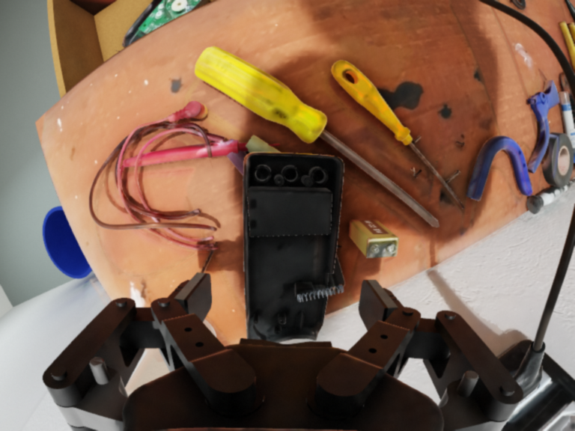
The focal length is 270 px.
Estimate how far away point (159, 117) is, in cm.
18.9
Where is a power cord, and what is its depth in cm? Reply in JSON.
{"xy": [543, 327], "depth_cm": 7.4}
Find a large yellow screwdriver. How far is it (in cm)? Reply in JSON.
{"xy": [262, 102], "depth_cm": 16.6}
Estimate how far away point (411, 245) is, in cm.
23.2
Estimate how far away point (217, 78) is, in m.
0.16
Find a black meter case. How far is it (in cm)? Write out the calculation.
Pixel: (278, 256)
Endpoints: (243, 246), (336, 249)
Apparent size = √((336 − 243)² + (249 − 246)²) = 93 px
Real size ≈ 6.9 cm
Depth = focal length × real size / apparent size = 270 × 6.9 / 93 = 20.0 cm
